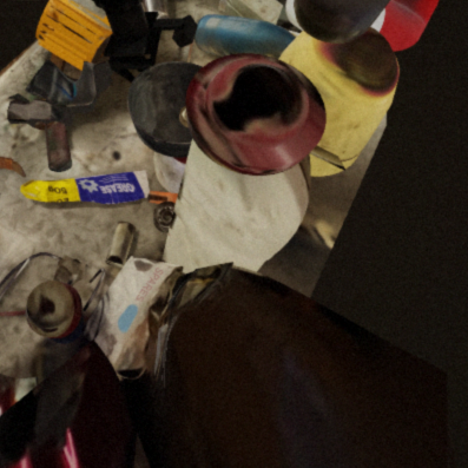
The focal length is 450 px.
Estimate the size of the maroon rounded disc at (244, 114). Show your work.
Actual size ≈ 16.4 cm
Edges: (186, 114), (326, 114)
Size in pixels = 326 - 186 = 140 px
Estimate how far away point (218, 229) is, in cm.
60.8
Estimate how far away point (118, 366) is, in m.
0.593
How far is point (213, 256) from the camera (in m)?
0.651
